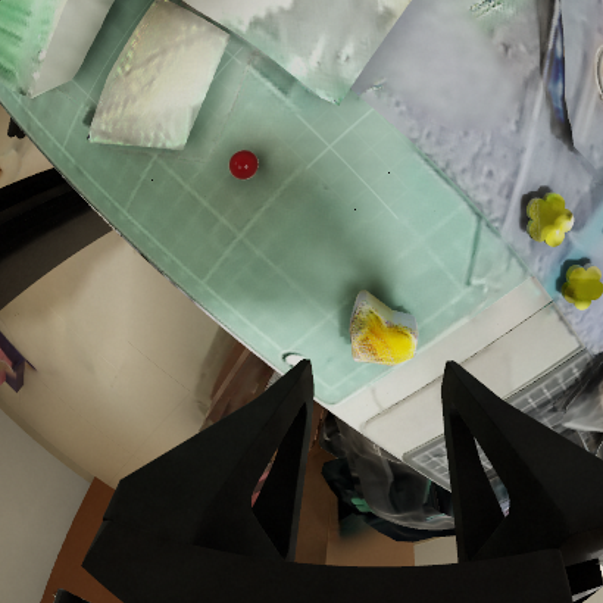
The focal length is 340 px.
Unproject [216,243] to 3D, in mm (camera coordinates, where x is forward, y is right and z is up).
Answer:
(137, -35, 24)

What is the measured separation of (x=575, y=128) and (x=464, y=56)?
4.4cm

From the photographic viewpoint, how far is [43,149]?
12.8 centimetres

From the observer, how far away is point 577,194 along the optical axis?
0.308ft

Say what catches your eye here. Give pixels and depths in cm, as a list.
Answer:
- small flat rectangle [136, 100]: 10.4 cm

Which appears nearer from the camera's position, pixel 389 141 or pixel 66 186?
pixel 389 141

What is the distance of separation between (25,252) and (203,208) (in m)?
0.359

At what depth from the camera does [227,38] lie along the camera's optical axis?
0.088 metres

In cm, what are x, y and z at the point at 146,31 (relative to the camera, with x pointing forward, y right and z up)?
(8.9, -6.2, 9.7)

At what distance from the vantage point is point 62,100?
0.114m

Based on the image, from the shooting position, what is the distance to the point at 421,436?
175mm

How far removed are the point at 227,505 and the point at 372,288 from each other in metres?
0.103

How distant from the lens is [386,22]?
0.073 meters

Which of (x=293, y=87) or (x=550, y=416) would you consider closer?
(x=293, y=87)

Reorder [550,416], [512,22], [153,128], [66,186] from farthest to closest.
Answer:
[66,186]
[550,416]
[153,128]
[512,22]

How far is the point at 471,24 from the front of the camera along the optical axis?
76 millimetres

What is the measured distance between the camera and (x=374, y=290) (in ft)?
0.441
